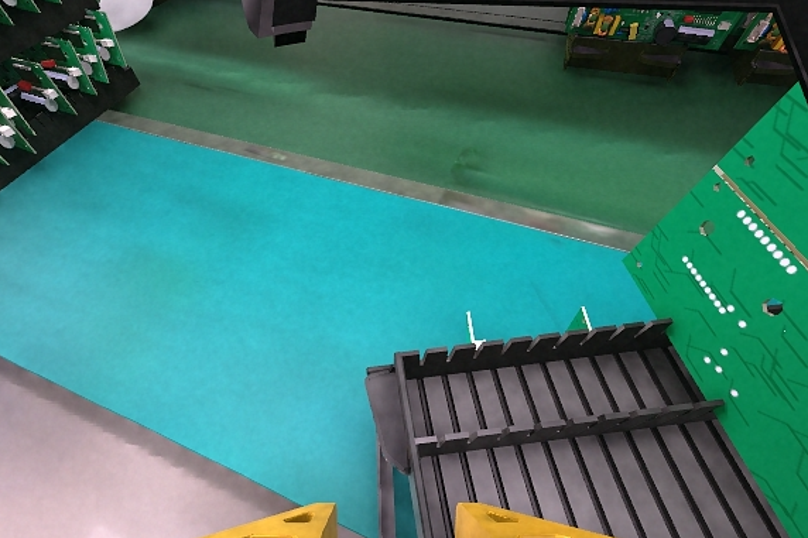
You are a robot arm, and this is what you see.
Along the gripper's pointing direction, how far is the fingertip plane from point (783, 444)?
37 mm
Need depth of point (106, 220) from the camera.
382 mm
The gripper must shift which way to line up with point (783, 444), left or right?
Right
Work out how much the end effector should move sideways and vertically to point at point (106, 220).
Left: 291 mm / up: 101 mm
